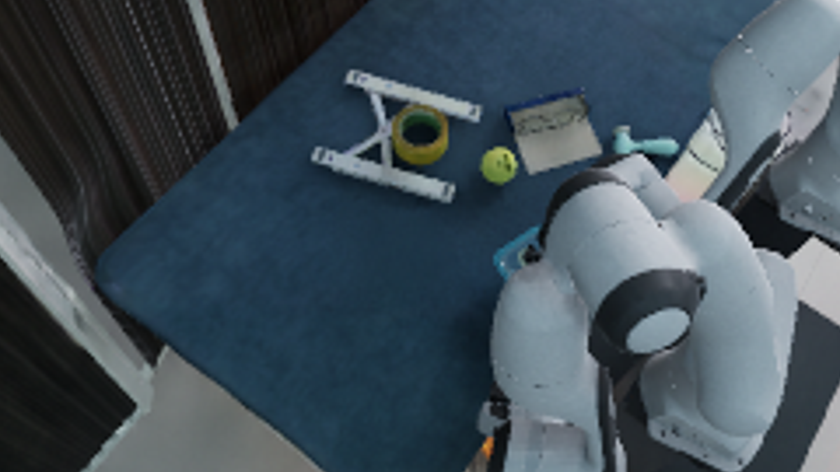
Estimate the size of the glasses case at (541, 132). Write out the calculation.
True size ≈ 15.7 cm
Edge pixels: (514, 141), (587, 120)
Size in the image = √((587 − 514)² + (141 − 120)²) = 76 px
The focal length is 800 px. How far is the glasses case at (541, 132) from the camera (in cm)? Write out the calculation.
Distance = focal length × true size / size in the image = 800 × 15.7 / 76 = 165.3 cm
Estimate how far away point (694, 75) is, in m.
1.70
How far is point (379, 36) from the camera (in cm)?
166.1
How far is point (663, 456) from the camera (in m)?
1.44
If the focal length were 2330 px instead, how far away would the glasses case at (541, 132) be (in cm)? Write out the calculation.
Distance = focal length × true size / size in the image = 2330 × 15.7 / 76 = 481.3 cm
